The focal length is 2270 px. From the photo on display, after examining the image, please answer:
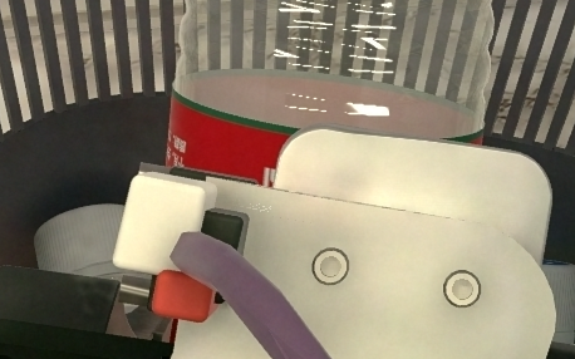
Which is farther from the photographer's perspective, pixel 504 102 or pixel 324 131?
pixel 504 102

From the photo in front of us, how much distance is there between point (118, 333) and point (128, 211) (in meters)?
0.089

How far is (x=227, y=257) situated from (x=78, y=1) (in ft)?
1.802

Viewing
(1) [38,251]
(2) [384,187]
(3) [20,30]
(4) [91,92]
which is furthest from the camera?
(4) [91,92]

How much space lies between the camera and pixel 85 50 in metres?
0.810

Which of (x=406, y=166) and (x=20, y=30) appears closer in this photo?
(x=406, y=166)

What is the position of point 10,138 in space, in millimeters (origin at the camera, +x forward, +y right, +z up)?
(580, -71, 10)

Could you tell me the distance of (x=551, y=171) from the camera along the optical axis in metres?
0.592

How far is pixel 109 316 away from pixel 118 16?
0.172 m

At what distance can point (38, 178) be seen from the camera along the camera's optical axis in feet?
1.990

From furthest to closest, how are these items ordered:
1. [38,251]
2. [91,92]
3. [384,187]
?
[91,92] > [38,251] > [384,187]

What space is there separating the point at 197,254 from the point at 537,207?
2.40 inches

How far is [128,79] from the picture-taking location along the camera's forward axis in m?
0.576

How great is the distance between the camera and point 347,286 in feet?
1.094

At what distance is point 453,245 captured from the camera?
0.334m

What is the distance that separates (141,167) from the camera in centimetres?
34.2

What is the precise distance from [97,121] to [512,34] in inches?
4.62

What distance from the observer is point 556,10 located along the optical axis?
2.701 ft

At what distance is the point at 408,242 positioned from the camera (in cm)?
33.4

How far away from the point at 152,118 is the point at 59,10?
0.244 meters

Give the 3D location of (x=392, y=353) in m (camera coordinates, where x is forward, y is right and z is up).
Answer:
(0.334, 0.015, -0.026)

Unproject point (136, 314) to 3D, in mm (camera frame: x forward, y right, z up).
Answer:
(464, -31, -28)
